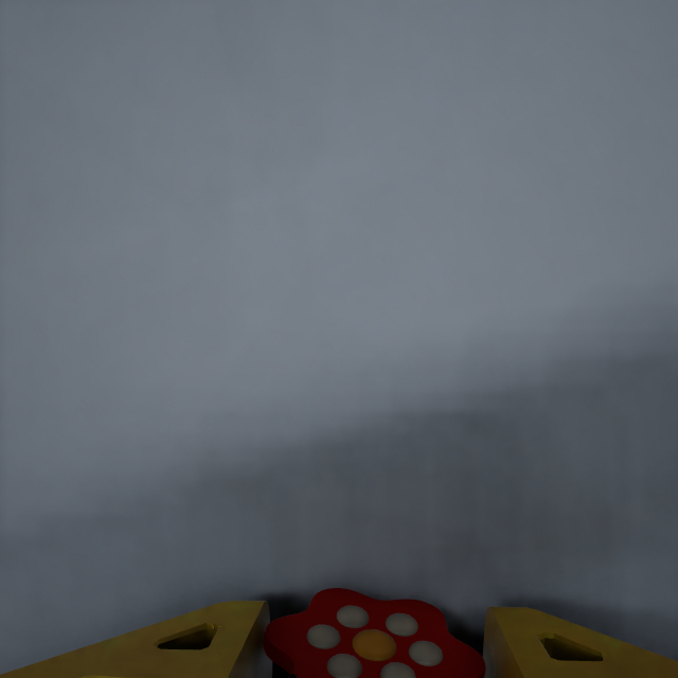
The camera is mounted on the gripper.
Input: More than 20 cm between the camera and the spot at pixel 506,83?
A: Yes B: No
Output: B
Input: the depth at the spot at pixel 0,129?
A: 9 cm B: 15 cm C: 6 cm D: 4 cm
Output: A
Input: Need depth of the spot at pixel 425,1 from the camera.
A: 9 cm B: 6 cm
Output: A
Input: Using depth, how far is the spot at pixel 0,129 from the spot at pixel 506,83?
A: 6 cm B: 2 cm C: 4 cm D: 3 cm
Output: A
Input: How far is the spot at pixel 348,38 from me, looking through this camera?
A: 16 cm B: 3 cm C: 5 cm D: 9 cm
Output: D
